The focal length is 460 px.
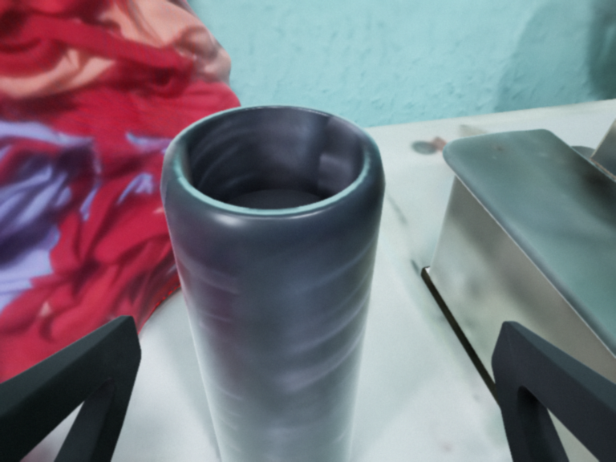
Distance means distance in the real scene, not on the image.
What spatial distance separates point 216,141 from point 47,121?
0.455 feet

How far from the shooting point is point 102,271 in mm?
258

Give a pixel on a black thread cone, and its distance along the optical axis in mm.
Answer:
(295, 354), 129 mm

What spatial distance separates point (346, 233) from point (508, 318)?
15.7 cm

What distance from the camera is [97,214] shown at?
0.27 meters

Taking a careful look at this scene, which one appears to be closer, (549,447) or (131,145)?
(549,447)

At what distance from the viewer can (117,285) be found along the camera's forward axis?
263 mm

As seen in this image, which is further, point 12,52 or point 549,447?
point 12,52

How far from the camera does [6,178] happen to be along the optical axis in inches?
8.79

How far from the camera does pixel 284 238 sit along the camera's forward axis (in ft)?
0.33

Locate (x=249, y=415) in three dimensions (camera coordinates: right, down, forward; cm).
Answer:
(-2.0, 6.2, 15.3)

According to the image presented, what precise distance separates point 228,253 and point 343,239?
1.07 inches

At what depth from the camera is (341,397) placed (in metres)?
0.16

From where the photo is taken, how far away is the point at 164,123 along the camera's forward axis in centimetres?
25.7

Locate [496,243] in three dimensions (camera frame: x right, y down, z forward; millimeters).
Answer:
(94, 6, 228)

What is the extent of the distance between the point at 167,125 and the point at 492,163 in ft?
0.60

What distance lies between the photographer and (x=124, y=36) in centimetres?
24.1

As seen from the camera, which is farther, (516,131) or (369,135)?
(516,131)
